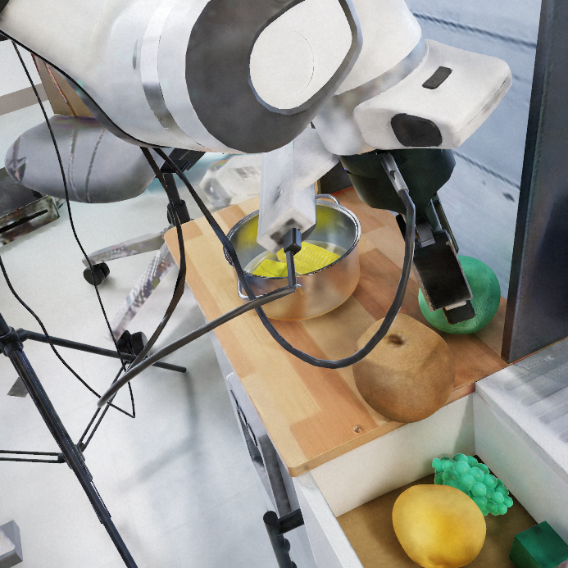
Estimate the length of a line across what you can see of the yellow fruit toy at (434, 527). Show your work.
True size ≈ 6.5 cm
Edge pixels: (393, 527), (485, 527)
Size in the image = 485 − 393 = 92 px
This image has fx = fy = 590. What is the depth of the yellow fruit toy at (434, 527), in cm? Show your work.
Distance = focal length × true size ÷ size in the image = 590 × 6.5 ÷ 92 = 41.7 cm
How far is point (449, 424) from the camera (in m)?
0.49
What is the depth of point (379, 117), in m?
0.36
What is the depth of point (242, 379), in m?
0.52
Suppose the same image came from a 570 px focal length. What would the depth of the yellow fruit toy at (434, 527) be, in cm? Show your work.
Distance = focal length × true size ÷ size in the image = 570 × 6.5 ÷ 92 = 40.3 cm
